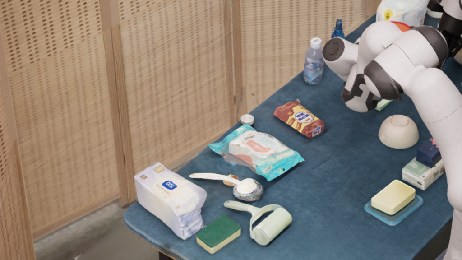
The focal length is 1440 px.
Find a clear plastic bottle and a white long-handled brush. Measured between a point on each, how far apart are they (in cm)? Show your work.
Clear plastic bottle: pixel (314, 65), depth ~ 426.5 cm
White long-handled brush: pixel (243, 188), depth ~ 392.7 cm
Difference in the image plane ~ 41.0 cm
Depth difference = 426.5 - 392.7 = 33.8 cm
Distance = sqrt(difference in the image plane**2 + depth difference**2) = sqrt(41.0**2 + 33.8**2) = 53.1 cm
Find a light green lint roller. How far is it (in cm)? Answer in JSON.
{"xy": [234, 205], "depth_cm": 388.0}
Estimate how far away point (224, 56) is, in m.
5.024
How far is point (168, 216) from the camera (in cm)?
382.6
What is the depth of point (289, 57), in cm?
509.4
